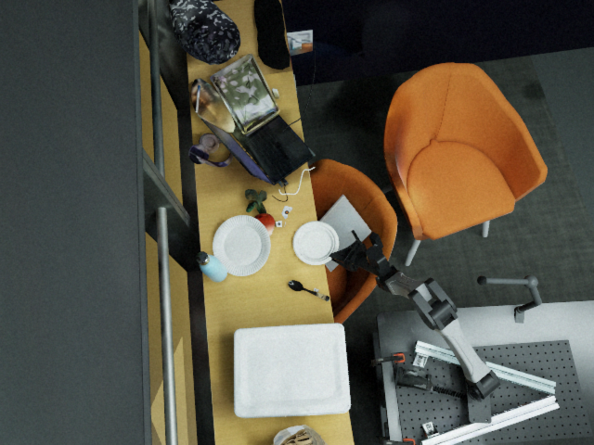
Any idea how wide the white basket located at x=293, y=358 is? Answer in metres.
around 0.36 metres
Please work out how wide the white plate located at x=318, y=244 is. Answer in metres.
around 0.17 metres
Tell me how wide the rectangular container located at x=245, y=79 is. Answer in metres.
around 0.20 metres
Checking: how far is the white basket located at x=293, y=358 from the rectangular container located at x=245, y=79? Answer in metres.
around 1.17 metres
